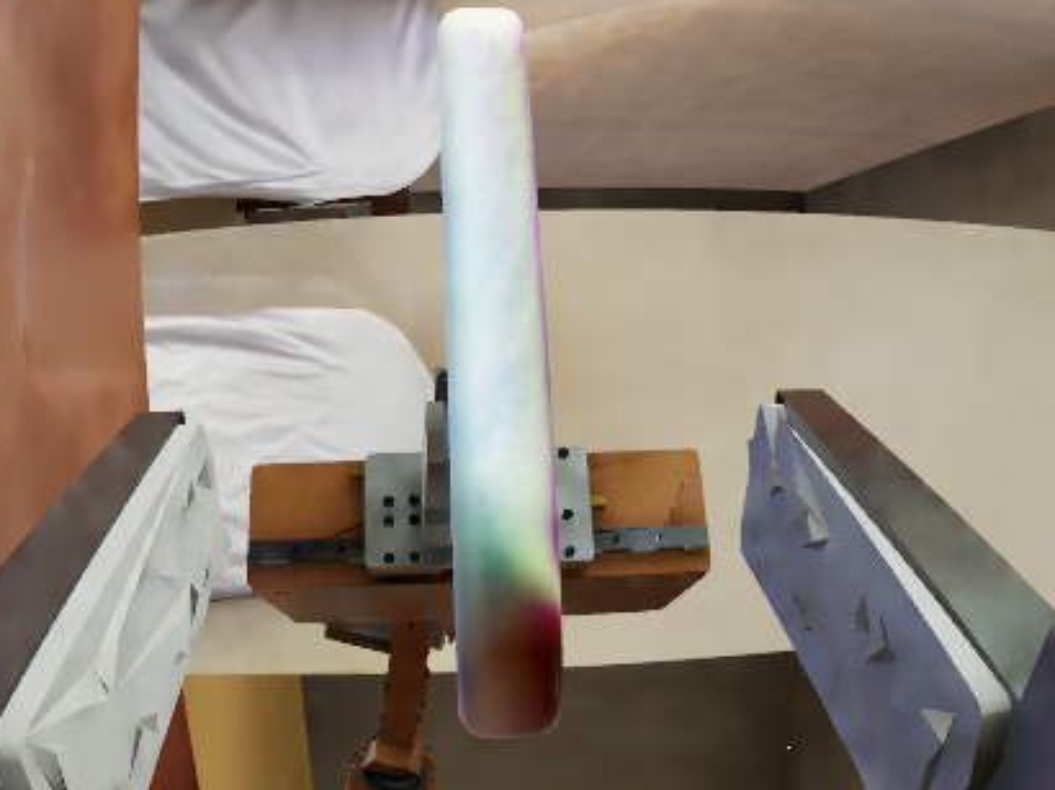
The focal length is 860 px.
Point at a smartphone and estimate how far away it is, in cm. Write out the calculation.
Location: (510, 279)
Endpoints: (447, 374), (547, 371)
Size in the image = √((547 − 447)² + (374 − 371)²) = 100 px
Real size ≈ 1.0 cm
Depth = focal length × real size / size in the image = 860 × 1.0 / 100 = 8.6 cm
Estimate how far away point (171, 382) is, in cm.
109.8
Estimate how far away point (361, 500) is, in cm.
28.7
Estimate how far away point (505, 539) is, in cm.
8.2
